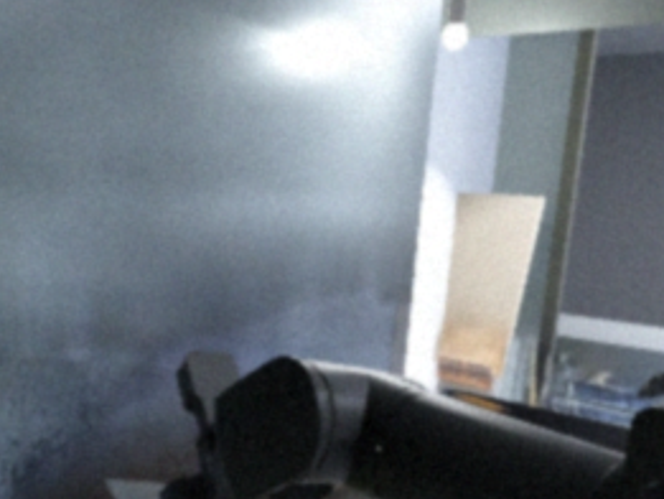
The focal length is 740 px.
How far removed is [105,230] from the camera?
97.6 cm

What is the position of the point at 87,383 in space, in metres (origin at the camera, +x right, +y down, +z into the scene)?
(-0.336, 0.183, 0.970)

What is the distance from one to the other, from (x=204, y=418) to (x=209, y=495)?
62 mm

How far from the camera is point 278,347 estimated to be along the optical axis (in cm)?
140.2

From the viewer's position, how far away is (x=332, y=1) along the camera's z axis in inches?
56.61

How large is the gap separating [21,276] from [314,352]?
0.771 metres

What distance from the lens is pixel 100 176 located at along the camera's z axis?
959 millimetres

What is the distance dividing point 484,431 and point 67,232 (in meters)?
0.669

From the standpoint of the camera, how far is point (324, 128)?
4.807 ft

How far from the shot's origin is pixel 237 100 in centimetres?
121.0

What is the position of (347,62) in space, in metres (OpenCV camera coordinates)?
(0.019, -0.362, 1.516)

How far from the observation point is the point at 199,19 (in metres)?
1.108

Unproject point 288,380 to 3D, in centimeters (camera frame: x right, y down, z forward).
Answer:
(-2.7, 7.9, 44.4)

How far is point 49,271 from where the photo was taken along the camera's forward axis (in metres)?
0.895

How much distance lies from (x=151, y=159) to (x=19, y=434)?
421 millimetres

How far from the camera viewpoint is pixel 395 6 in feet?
5.504
